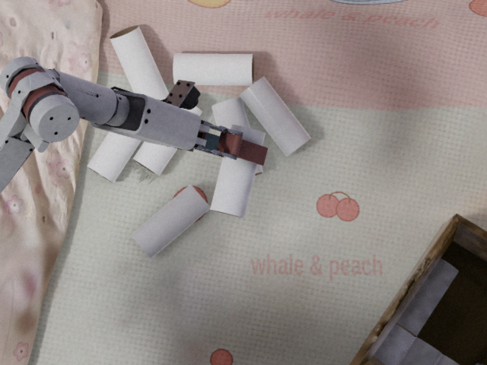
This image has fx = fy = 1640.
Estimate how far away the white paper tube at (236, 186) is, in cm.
192.9
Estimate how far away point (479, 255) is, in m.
2.084
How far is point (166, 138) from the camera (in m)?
1.747
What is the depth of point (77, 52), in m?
2.078
